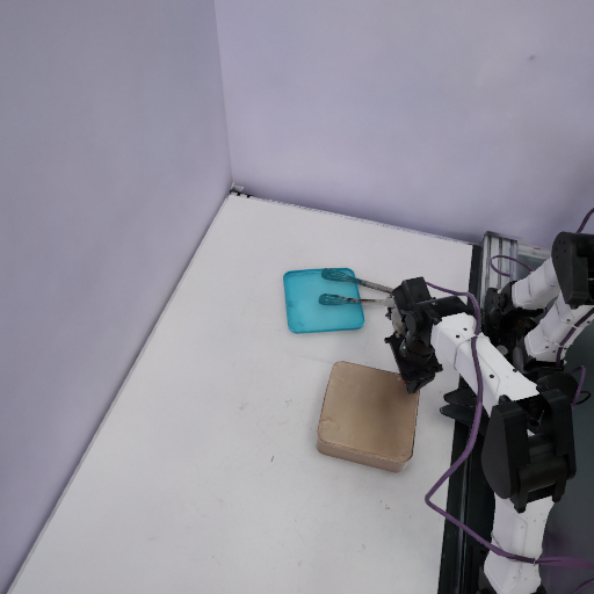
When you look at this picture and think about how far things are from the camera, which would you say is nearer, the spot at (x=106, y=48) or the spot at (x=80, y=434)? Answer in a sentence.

Comparing the spot at (x=106, y=48) with the spot at (x=80, y=434), the nearer to the camera is the spot at (x=106, y=48).

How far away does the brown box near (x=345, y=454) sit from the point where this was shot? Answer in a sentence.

The depth of the brown box near (x=345, y=454) is 38.0 in.

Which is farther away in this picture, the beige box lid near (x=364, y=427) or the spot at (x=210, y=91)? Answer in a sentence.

Of the beige box lid near (x=364, y=427) and the spot at (x=210, y=91), the one sitting further away is the spot at (x=210, y=91).

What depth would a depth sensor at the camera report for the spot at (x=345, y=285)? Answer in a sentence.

The camera is separated from the spot at (x=345, y=285) by 49.4 in.

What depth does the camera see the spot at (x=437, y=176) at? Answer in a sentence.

The camera's distance to the spot at (x=437, y=176) comes out to 50.6 in.

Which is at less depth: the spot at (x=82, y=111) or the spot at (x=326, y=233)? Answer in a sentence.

Comparing the spot at (x=82, y=111) with the spot at (x=326, y=233), the nearer to the camera is the spot at (x=82, y=111).

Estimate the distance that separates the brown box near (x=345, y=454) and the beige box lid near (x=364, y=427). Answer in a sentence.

distance from the brown box near (x=345, y=454) to the beige box lid near (x=364, y=427) is roughly 2.5 in

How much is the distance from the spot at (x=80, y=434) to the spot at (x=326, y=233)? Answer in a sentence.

Between the spot at (x=80, y=434) and the spot at (x=326, y=233), the distance is 30.8 in.

